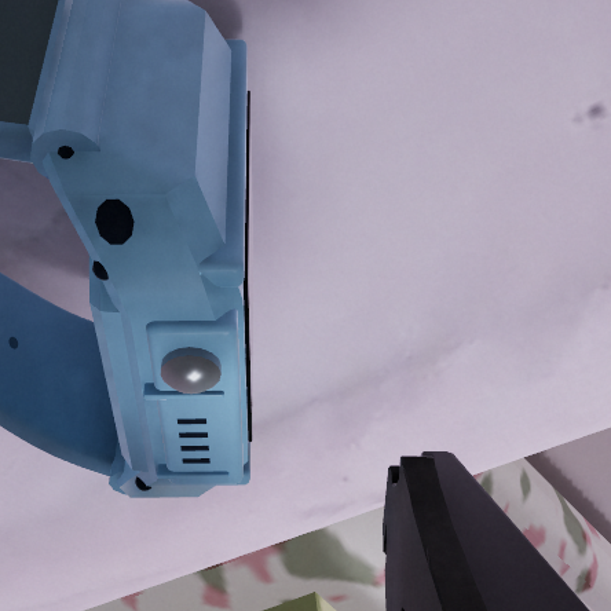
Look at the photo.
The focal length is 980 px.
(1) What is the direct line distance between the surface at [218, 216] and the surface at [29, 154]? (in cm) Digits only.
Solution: 1.8
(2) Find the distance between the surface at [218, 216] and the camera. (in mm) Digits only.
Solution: 90
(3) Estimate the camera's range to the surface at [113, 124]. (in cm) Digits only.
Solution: 8.6
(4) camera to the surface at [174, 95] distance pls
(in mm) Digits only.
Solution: 92
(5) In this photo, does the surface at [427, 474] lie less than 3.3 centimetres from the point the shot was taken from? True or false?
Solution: False
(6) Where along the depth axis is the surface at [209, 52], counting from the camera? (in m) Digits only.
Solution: 0.101
